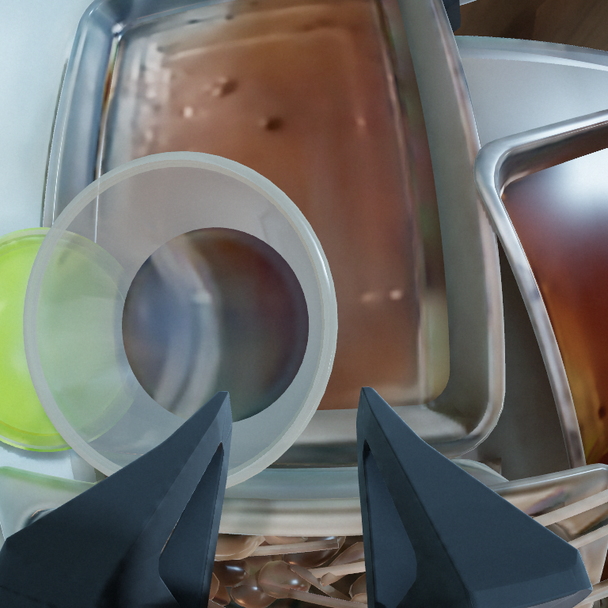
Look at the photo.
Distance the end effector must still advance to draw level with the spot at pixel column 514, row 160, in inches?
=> 5.4
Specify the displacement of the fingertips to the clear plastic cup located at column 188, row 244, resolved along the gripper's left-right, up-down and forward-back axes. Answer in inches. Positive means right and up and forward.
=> (-2.4, 0.1, 4.7)
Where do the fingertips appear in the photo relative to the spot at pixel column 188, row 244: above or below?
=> below
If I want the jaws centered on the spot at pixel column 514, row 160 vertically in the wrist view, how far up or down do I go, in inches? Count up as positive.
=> 2.2
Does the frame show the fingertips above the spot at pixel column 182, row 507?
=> yes
